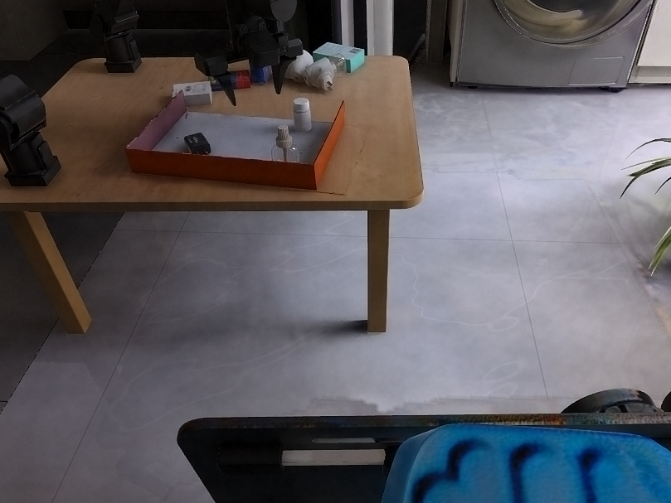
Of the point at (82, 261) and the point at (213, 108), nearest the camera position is the point at (213, 108).
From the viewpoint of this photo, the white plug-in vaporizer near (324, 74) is 46 inches away.
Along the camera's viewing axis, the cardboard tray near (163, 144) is 41 inches out.
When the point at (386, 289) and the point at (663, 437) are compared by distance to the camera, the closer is the point at (663, 437).
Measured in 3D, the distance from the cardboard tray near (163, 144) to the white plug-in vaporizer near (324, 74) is 15 inches.
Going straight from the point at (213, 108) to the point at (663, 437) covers 38 inches.
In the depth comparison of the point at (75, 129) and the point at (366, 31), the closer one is the point at (75, 129).
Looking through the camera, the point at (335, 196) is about 36 inches away.
